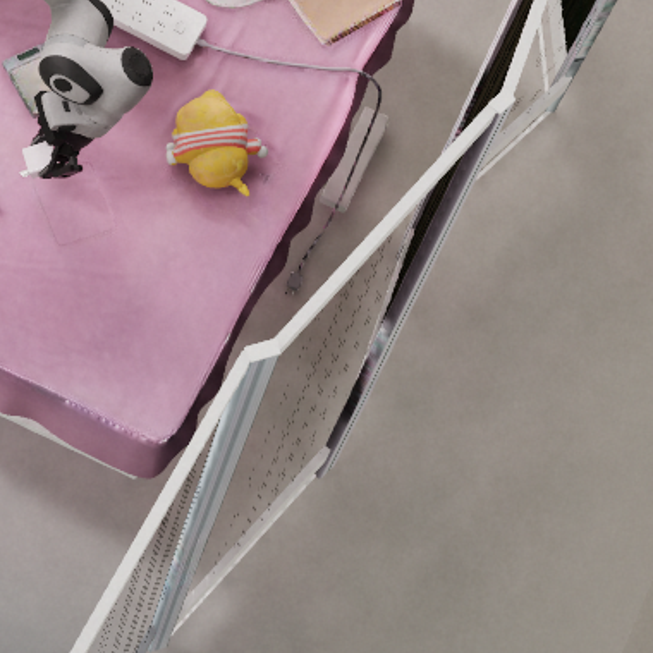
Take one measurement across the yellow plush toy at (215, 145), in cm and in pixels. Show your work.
True size ~ 14.8 cm
Opposite edges: (199, 183), (233, 108)
Apparent size = sqrt((233 - 199)**2 + (183 - 108)**2) = 82 px
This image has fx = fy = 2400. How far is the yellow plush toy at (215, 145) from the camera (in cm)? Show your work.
Distance = focal length * true size / apparent size = 2400 * 14.8 / 82 = 433.2 cm
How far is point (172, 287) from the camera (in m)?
4.289
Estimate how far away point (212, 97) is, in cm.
431.0
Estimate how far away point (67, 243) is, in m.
4.274
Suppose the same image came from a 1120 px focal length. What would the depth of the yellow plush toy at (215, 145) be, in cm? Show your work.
Distance = focal length * true size / apparent size = 1120 * 14.8 / 82 = 202.1 cm
